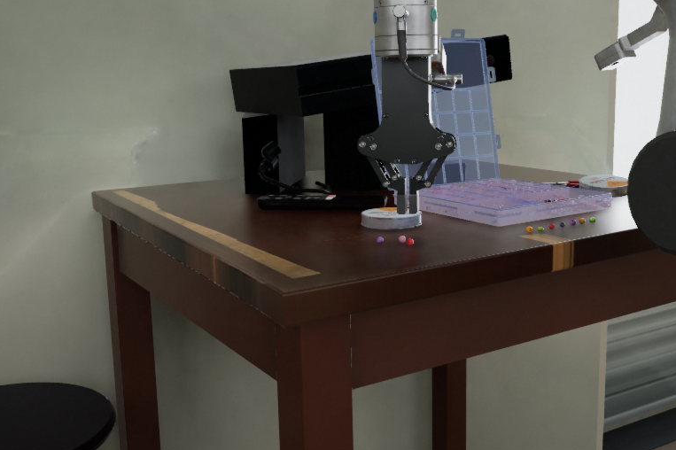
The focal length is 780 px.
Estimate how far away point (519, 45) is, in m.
1.585
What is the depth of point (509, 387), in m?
1.704
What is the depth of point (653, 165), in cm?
64.9
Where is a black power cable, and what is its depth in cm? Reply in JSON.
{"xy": [261, 172], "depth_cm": 104.4}
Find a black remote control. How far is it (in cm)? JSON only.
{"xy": [330, 202], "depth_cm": 94.7}
